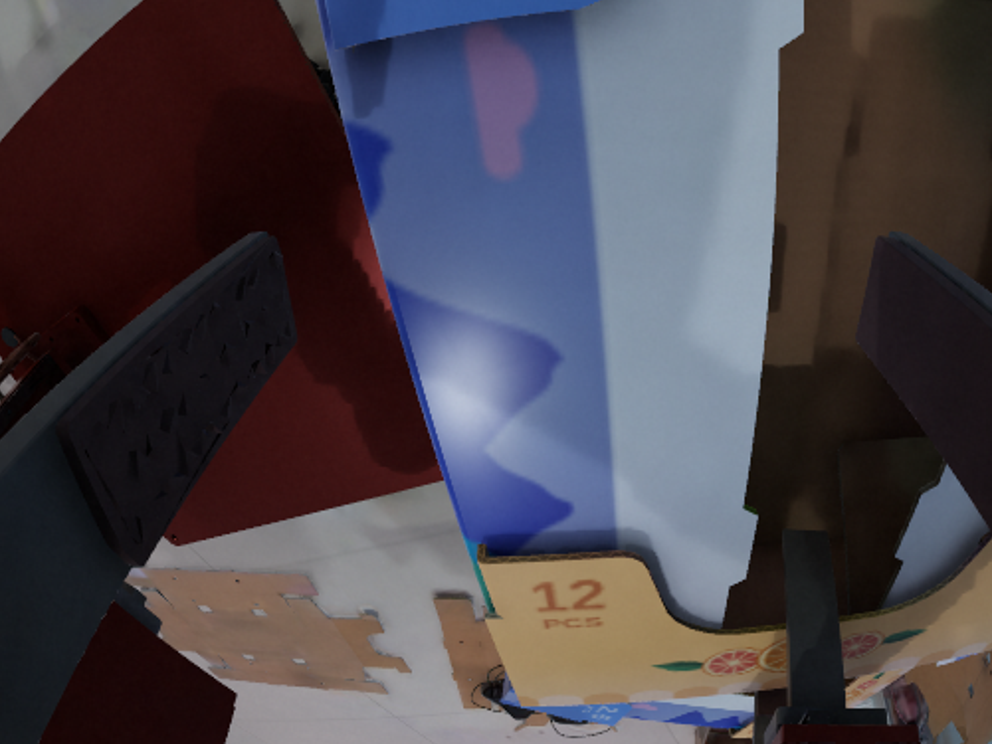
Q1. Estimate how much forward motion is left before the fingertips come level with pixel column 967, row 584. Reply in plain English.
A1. 4.8 cm more.

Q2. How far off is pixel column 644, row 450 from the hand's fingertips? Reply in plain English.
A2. Approximately 8.5 cm.

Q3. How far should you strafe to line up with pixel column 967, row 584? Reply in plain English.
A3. I'd say 16.3 cm to the right.

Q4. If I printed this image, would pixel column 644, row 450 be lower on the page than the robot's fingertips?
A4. Yes.

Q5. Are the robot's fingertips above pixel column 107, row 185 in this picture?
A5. No.

